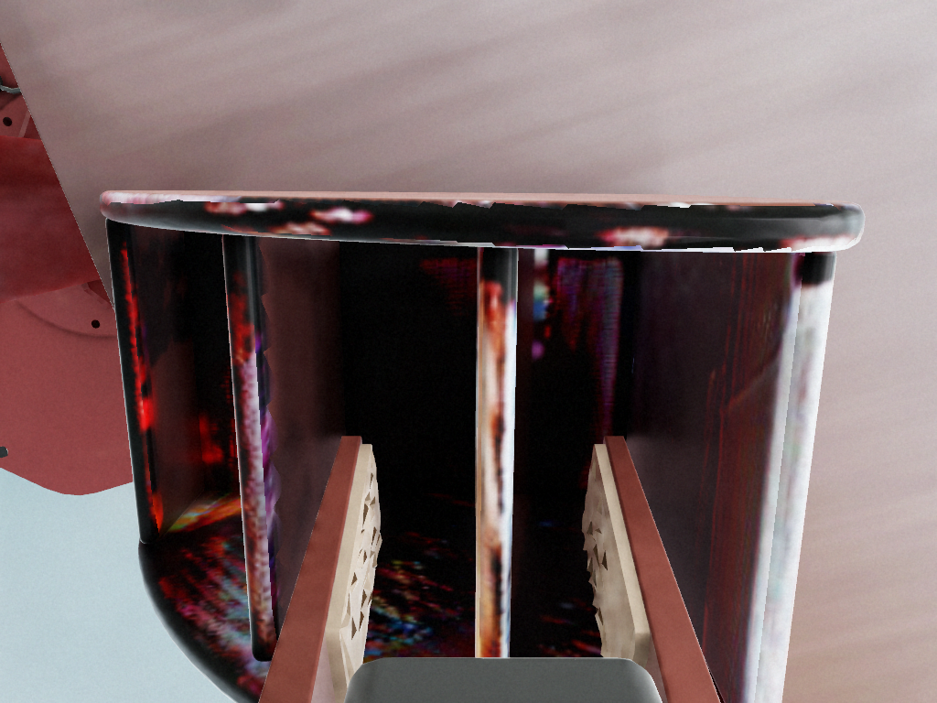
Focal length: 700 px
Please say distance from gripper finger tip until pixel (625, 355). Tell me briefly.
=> Right now, pixel (625, 355) is 0.097 metres from the gripper tips.
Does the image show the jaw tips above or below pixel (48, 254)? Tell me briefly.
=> The jaw tips appear below pixel (48, 254) in the image.
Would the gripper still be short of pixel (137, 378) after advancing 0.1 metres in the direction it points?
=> no
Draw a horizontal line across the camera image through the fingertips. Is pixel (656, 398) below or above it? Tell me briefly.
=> Pixel (656, 398) appears above the fingertips in the camera image.
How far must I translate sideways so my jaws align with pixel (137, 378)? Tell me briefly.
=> The arm's lateral step to align the jaws with pixel (137, 378) is 0.088 metres left.
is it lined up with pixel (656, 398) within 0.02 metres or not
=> no
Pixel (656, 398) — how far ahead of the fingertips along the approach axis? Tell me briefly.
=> The along-axis distance from the fingertips to pixel (656, 398) works out to 0.052 metres.
